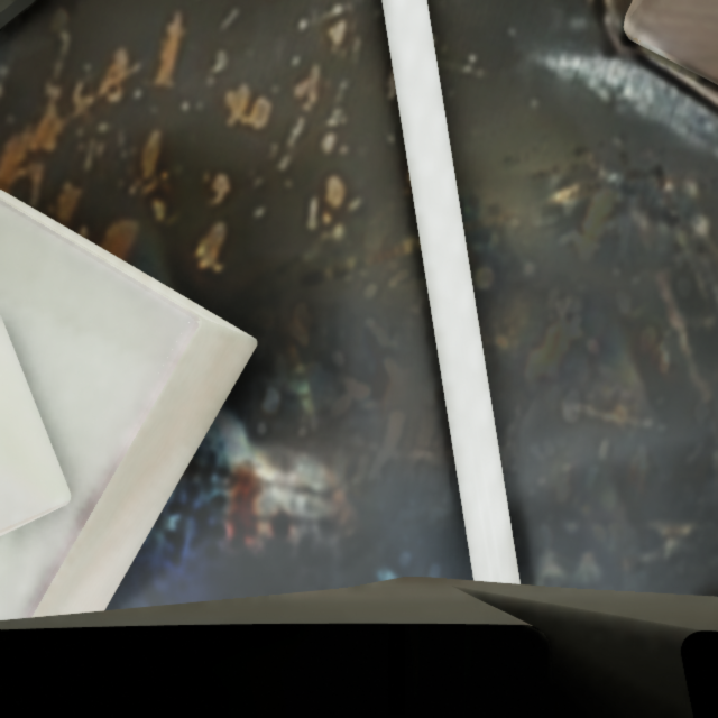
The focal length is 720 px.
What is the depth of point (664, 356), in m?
0.173
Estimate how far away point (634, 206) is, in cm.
17.4
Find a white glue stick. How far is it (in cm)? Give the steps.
Pixel: (477, 424)
Opposite edges: (428, 295), (473, 288)
Size in pixels = sqrt((473 - 428)^2 + (295 - 288)^2) = 46 px
True size: about 1.0 cm
Depth = focal length * true size / size in pixels = 720 * 1.0 / 46 = 15.7 cm
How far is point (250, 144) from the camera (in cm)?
17.6
